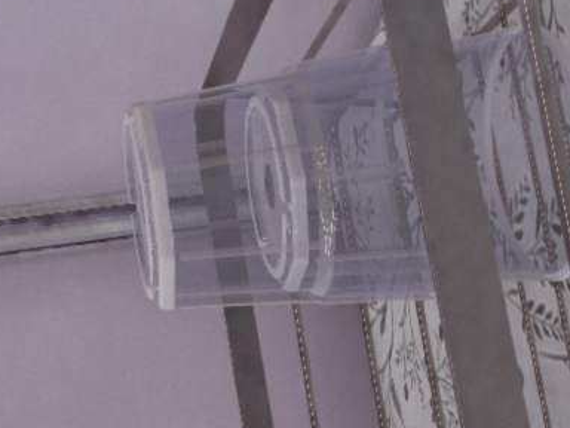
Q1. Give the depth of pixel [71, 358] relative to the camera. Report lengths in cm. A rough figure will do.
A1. I'd estimate 79 centimetres.

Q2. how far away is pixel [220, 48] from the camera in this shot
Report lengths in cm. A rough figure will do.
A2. 46 centimetres, roughly.

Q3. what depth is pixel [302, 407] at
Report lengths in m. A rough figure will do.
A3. Looks like 0.80 metres.

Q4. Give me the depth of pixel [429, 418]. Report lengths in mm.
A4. I'd say 647 millimetres.

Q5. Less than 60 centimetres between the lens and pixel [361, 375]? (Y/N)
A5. N

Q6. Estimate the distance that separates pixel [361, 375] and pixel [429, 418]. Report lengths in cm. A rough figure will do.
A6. The distance is about 17 centimetres.

